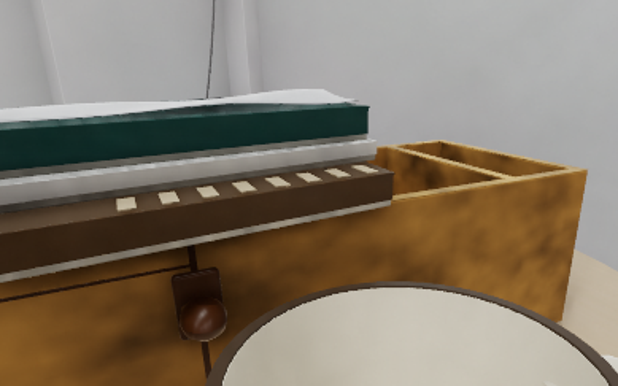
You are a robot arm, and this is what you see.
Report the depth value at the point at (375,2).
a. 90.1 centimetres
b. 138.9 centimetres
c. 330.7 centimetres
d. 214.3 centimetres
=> b
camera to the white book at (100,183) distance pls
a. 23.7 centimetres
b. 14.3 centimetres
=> b
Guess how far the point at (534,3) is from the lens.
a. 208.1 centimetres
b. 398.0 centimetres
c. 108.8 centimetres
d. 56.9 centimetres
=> c
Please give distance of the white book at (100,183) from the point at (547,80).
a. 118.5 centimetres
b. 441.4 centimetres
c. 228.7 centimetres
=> a
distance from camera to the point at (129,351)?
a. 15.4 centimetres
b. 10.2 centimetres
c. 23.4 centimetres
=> a
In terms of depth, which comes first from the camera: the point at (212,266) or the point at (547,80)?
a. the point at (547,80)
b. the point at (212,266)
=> b
